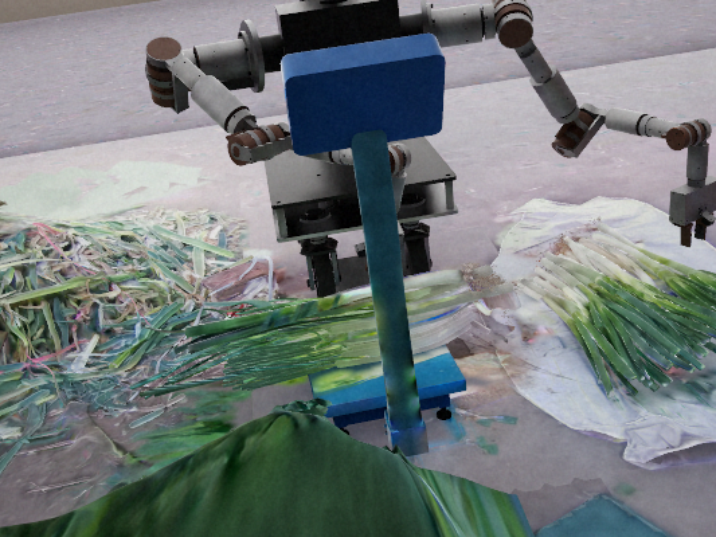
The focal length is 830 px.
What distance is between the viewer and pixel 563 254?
7.895 feet

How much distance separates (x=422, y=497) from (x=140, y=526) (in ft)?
1.355

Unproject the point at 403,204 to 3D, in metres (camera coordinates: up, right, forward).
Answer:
(0.166, 0.119, 2.170)

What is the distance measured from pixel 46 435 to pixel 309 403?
34.26 inches

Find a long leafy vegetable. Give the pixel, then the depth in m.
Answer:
[623, 326], 1.948 m

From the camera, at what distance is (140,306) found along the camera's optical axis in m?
2.370

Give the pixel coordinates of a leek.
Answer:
(225,333)

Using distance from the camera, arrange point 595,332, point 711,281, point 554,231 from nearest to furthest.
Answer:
point 595,332 < point 711,281 < point 554,231

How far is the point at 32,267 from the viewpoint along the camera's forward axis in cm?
227.7

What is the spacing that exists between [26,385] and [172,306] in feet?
1.512

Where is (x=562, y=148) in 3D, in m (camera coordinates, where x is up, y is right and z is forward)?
(0.318, 0.539, 2.216)

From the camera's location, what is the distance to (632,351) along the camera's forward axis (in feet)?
6.109

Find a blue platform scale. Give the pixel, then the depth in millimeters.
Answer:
(372, 113), 1332 millimeters

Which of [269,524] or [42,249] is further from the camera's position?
[42,249]

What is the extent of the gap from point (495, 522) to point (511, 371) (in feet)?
2.263

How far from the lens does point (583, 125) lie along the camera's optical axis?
7.245 feet

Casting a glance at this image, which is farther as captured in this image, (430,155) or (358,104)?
(430,155)

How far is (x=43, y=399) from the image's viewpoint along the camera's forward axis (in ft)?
6.726

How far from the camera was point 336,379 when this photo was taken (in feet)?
6.004

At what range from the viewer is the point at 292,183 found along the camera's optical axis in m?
2.175
